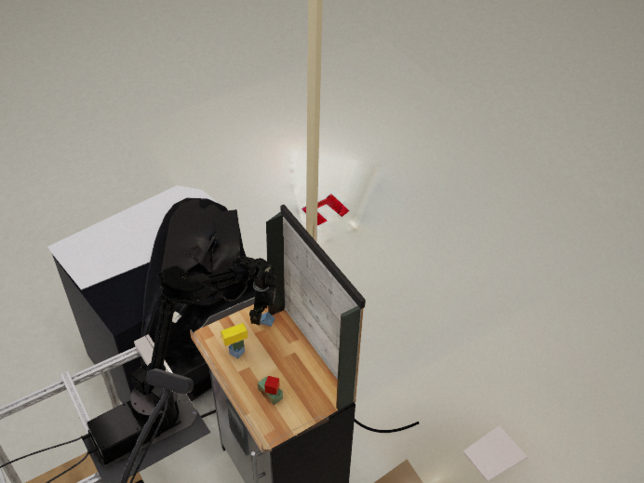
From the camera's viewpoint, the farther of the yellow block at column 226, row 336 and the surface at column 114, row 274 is the surface at column 114, row 274.
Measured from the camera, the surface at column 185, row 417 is one hundred seventy-four centimetres away.
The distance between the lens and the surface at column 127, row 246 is two hundred twenty centimetres.
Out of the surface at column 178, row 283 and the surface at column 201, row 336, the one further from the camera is the surface at column 201, row 336.
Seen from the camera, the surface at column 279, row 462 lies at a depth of one hundred seventy-seven centimetres.
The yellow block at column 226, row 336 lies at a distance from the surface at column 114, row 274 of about forty-nine centimetres.
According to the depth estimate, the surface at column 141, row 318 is two hundred two centimetres from the camera.
